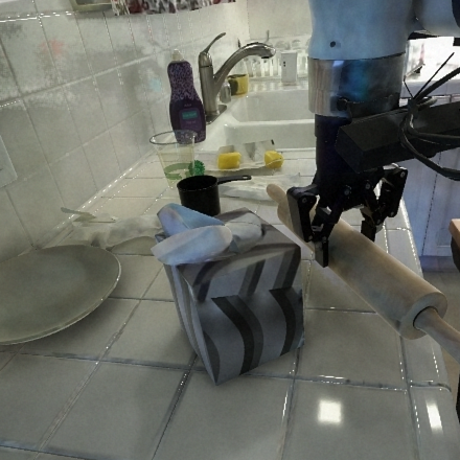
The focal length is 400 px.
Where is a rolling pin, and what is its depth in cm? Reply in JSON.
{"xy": [396, 304], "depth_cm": 37.8}
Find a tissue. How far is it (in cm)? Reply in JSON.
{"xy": [199, 243], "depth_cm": 33.2}
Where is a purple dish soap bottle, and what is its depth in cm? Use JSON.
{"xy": [184, 110], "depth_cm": 108.1}
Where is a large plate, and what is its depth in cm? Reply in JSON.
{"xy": [50, 297], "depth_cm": 54.9}
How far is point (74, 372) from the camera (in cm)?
44.0
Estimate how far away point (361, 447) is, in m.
0.338
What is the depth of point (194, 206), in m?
0.698
